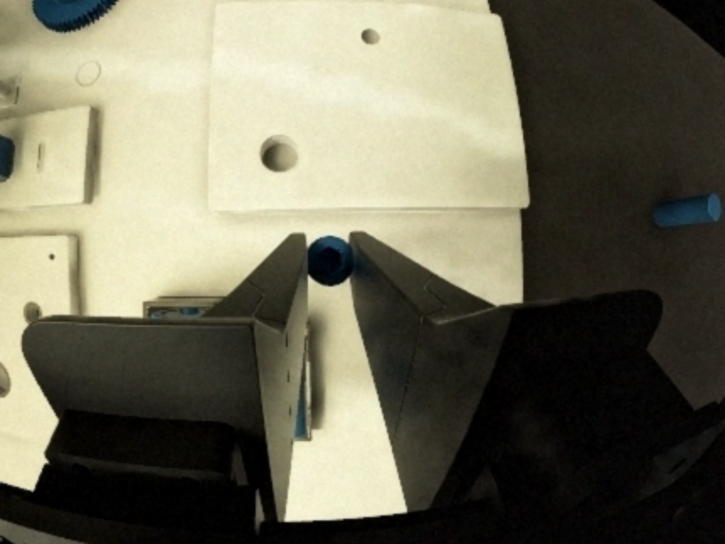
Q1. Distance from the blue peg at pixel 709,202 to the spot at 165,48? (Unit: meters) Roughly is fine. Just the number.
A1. 0.31

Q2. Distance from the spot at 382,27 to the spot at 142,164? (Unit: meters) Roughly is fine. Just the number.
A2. 0.13

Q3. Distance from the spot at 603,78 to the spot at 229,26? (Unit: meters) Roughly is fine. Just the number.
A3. 0.23

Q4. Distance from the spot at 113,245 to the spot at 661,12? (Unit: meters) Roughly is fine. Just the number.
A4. 0.43

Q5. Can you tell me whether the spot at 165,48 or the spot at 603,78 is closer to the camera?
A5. spot at 165,48

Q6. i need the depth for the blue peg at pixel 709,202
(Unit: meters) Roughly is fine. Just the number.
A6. 0.18

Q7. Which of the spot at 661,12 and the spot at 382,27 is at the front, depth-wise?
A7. spot at 382,27

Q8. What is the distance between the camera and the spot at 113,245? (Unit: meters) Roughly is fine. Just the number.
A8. 0.17

